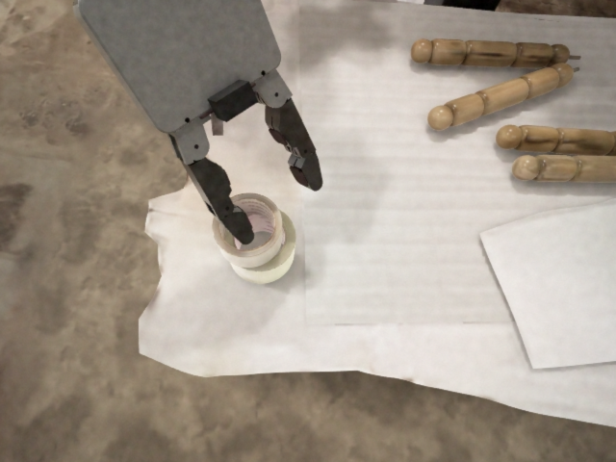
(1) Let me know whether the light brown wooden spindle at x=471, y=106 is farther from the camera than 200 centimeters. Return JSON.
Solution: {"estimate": false}
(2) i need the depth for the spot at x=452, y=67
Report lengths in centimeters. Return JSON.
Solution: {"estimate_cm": 78.6}
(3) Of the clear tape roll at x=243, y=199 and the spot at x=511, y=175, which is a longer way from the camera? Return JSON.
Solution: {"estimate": "spot at x=511, y=175"}
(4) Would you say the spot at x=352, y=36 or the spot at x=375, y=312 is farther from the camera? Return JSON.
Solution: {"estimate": "spot at x=352, y=36"}
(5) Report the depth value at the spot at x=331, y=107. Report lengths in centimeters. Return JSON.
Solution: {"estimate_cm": 72.8}
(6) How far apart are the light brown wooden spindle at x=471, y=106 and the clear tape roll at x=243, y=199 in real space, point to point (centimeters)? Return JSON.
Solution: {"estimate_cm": 46.5}
